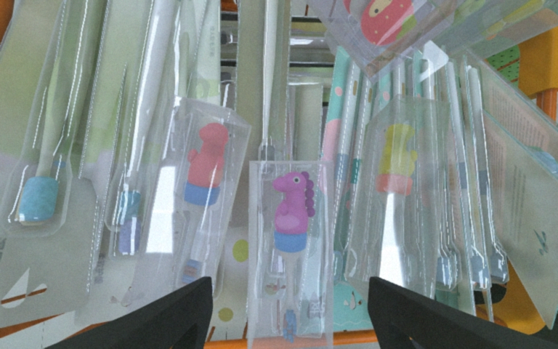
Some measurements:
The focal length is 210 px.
For this image, determine the depth of point (19, 284). In centimetres, please. Reply in plain English.
The camera sees point (19, 284) at a depth of 93.6 cm.
Measure the straight-line distance from point (232, 54) to the cartoon toothbrush pack at pixel (302, 201). In centimetres, please. Reply in plain English.
In the real scene, point (232, 54) and the cartoon toothbrush pack at pixel (302, 201) are separated by 19.4 cm, point to point.
which one closer to camera, point (232, 54) or the cartoon toothbrush pack at pixel (302, 201)? Reply in plain English.
From the camera's viewpoint, the closer of point (232, 54) and the cartoon toothbrush pack at pixel (302, 201) is the cartoon toothbrush pack at pixel (302, 201).
Next: point (393, 339) or point (17, 99), which is closer to the camera? Reply in plain English.
Looking at point (393, 339) and point (17, 99), what sits nearer the lens is point (393, 339).
How far into the scene is point (532, 326), counting from the camera in centimetres? Reply in plain English.
The camera depth at point (532, 326) is 19.7 cm.
distance from camera to point (510, 242) in centimetres? Reply in plain English.
From the viewpoint of this photo, point (510, 242) is 17.8 cm away.
what's the real distance point (212, 346) to point (532, 326)
In centimetres, please. Reply in plain English.
From point (212, 346) to point (532, 326) it is 29.0 cm.
I'm wondering how far point (17, 99) is from point (19, 284). In centimetres, please. Reply in plain English.
As the crow flies, point (19, 284) to point (17, 99) is 138.7 cm.
